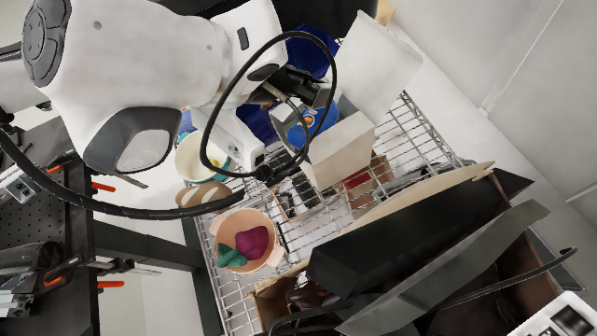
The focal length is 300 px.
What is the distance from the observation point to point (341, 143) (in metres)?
0.493

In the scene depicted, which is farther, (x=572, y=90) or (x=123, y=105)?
(x=572, y=90)

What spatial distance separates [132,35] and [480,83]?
1.434m

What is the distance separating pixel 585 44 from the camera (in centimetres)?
84.1

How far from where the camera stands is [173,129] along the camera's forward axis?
0.961ft

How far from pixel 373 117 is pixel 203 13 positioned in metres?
0.362

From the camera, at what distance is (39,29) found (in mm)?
209

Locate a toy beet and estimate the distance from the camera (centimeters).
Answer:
(247, 245), 54.5 centimeters

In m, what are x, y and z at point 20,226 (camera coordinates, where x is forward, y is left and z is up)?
(0.673, 0.620, -0.130)

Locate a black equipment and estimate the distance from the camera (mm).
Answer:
(381,250), 298 mm

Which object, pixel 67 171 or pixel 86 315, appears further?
pixel 67 171

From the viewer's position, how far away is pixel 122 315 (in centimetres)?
135.1

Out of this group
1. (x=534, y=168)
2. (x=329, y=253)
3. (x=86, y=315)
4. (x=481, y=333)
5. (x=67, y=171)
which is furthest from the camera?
(x=534, y=168)

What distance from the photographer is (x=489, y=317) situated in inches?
13.22

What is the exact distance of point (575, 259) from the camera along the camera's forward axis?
109.7 centimetres

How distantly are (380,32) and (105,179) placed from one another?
172.2 cm

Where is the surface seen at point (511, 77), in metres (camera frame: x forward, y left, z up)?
(1.134, -0.799, 0.337)

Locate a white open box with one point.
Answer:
[368, 45]

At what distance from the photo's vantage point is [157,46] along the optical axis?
238mm

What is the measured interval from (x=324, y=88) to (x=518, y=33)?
3.321ft
